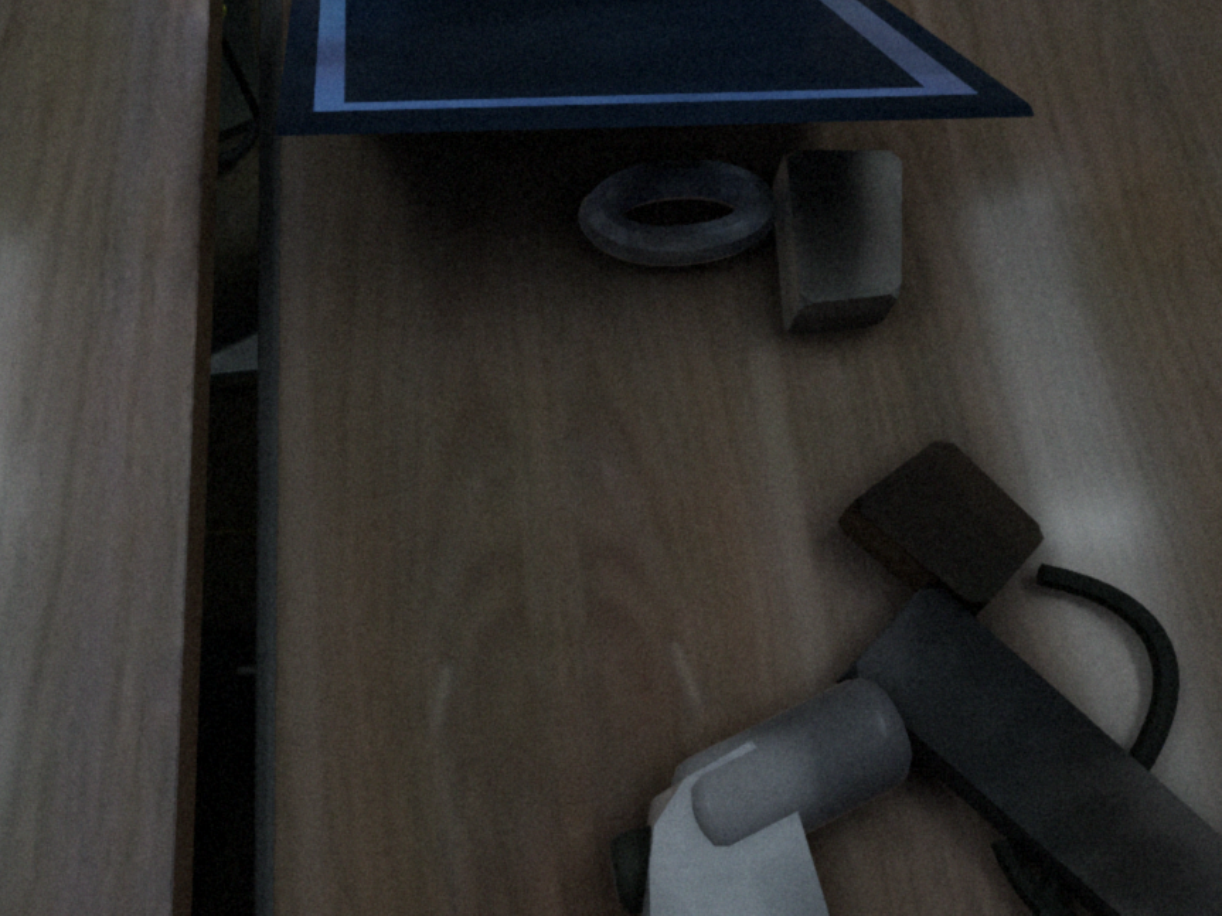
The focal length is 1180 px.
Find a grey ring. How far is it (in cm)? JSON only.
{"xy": [746, 215], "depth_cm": 48.7}
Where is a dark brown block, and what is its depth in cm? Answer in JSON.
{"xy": [928, 541], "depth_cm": 42.4}
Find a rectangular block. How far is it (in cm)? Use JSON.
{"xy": [829, 285], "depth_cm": 46.1}
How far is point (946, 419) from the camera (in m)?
0.47
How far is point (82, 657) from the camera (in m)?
0.38
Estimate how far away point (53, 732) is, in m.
0.37
